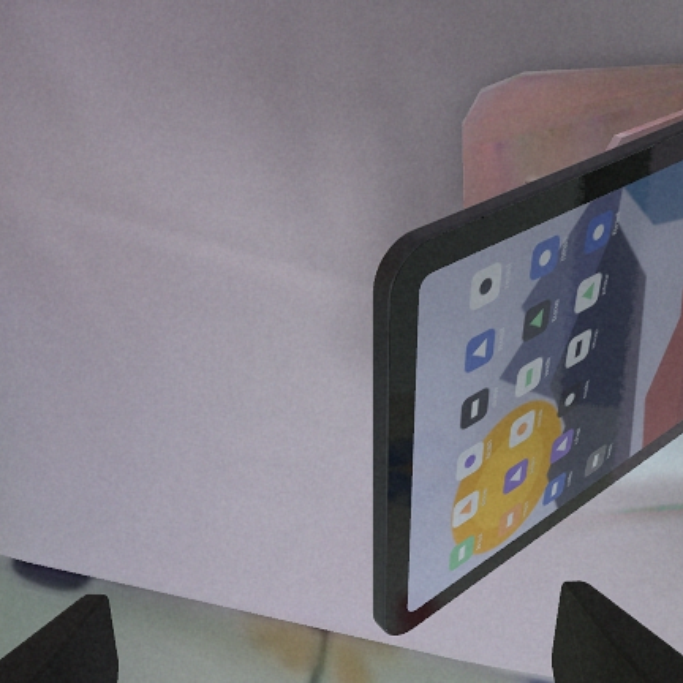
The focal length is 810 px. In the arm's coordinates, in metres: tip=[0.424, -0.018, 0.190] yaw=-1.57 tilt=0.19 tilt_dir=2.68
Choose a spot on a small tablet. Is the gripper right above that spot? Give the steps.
Small tablet: pixel (483, 321)
Where the gripper would land: (393, 79)
Gap right in the picture ≈ 0.028 m
Gap up in the picture ≈ -0.023 m
Picture right, in the arm's axes = (cos(yaw), sin(yaw)) = (cos(-1.57), sin(-1.57)) = (0.001, -1.000)
Picture up, in the arm's axes = (-sin(yaw), cos(yaw)) = (1.000, 0.001)
Move = gap right × picture right + gap up × picture up = 0.028 × (0.001, -1.000) + (-0.023) × (1.000, 0.001) = (-0.023, -0.028) m
Target = tip + move = (0.424, -0.018) + (-0.023, -0.028) = (0.401, -0.046) m
Length of the move = √((-0.023)² + (-0.028)²) = 0.036 m
Lined up (within 0.02 m)? 0.036 ≥ 0.02, so no
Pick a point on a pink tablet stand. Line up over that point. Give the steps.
Pink tablet stand: pixel (569, 128)
Where the gripper would land: (393, 79)
Gap right in the picture ≈ 0.067 m
Gap up in the picture ≈ -0.016 m
Picture right, in the arm's axes = (cos(yaw), sin(yaw)) = (cos(-1.57), sin(-1.57)) = (0.001, -1.000)
Picture up, in the arm's axes = (-sin(yaw), cos(yaw)) = (1.000, 0.001)
Move = gap right × picture right + gap up × picture up = 0.067 × (0.001, -1.000) + (-0.016) × (1.000, 0.001) = (-0.016, -0.067) m
Target = tip + move = (0.424, -0.018) + (-0.016, -0.067) = (0.408, -0.085) m
Length of the move = √((-0.016)² + (-0.067)²) = 0.069 m
Lined up before the move (within 0.02 m)? 0.069 ≥ 0.02, so no
